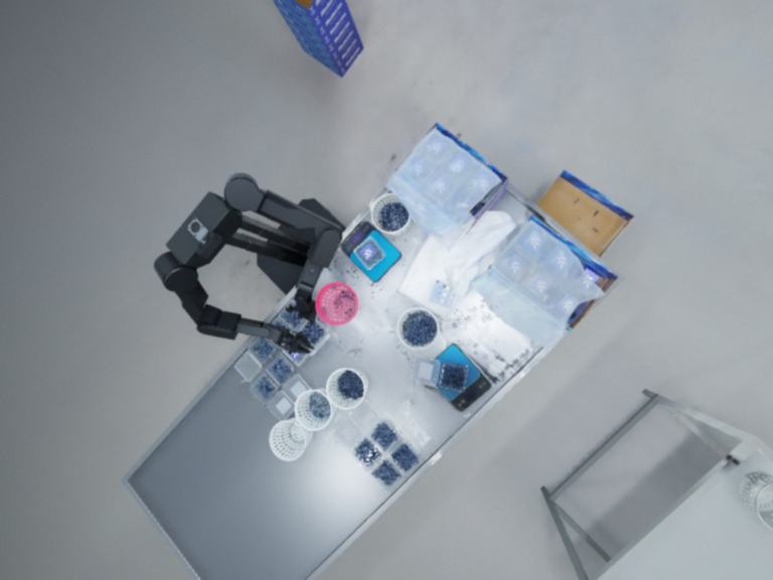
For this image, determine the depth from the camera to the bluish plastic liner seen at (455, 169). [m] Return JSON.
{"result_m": 1.55}
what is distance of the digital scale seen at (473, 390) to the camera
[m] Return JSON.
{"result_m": 1.62}
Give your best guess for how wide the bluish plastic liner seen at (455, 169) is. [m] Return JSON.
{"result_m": 0.36}
